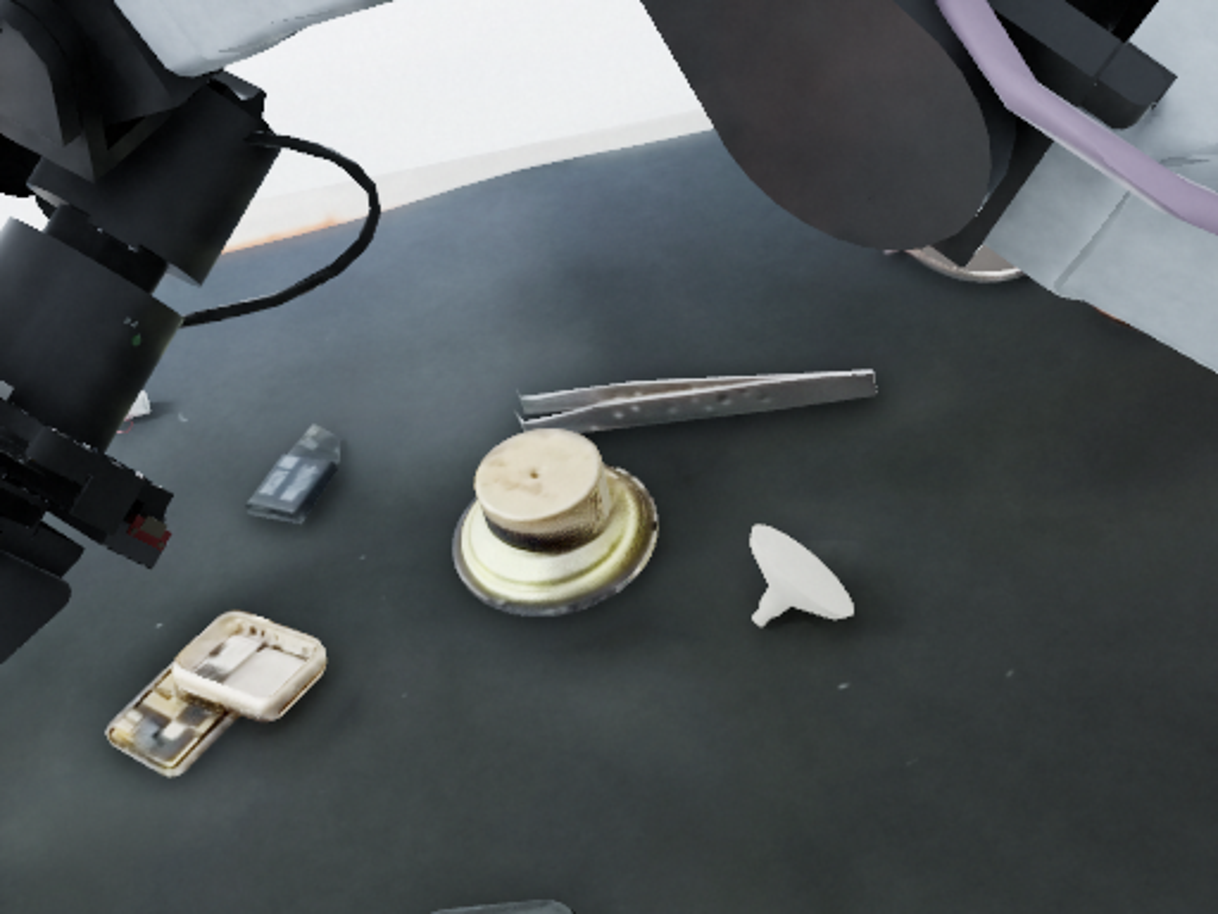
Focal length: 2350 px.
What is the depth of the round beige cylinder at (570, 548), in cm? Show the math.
Real span ≈ 5.7 cm
Edge pixels: (475, 472), (622, 590)
Span in the image = √((622 − 475)² + (590 − 472)²) = 189 px
Depth = focal length × real span ÷ span in the image = 2350 × 5.7 ÷ 189 = 70.9 cm
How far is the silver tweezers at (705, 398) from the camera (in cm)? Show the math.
Real span ≈ 11.8 cm
Edge pixels: (516, 414), (875, 385)
Span in the image = √((875 − 516)² + (414 − 385)²) = 360 px
Depth = focal length × real span ÷ span in the image = 2350 × 11.8 ÷ 360 = 77.0 cm
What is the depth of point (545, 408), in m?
0.774
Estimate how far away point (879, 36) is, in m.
0.420
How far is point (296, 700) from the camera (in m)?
0.704
